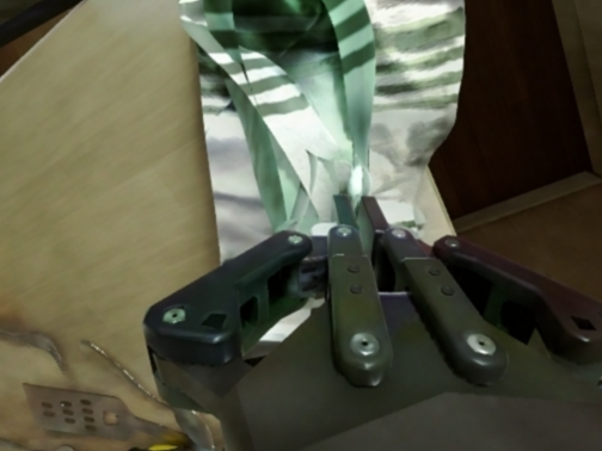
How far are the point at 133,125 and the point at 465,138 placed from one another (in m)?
1.04

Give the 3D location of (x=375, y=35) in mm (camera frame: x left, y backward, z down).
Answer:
(-45, -203, -113)

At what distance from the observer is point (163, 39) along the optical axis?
241 millimetres

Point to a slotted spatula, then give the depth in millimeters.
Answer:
[38, 415], 466 millimeters

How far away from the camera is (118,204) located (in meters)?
0.31

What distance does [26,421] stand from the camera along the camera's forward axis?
517mm

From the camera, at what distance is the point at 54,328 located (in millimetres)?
407

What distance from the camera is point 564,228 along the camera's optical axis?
2.814 feet

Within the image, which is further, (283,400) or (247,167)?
(247,167)

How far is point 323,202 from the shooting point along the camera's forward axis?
176mm

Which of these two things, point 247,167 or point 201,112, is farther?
point 201,112

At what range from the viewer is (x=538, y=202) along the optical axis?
39.46 inches

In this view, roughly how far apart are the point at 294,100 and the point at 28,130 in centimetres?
26.0

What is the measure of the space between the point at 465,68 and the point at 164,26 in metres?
0.99

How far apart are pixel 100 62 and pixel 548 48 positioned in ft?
3.66

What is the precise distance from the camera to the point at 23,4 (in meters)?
0.35

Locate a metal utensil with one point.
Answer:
[43,339]

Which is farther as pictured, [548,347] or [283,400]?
[548,347]

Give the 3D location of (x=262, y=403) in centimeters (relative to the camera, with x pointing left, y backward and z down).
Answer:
(0.7, -6.6, 3.4)
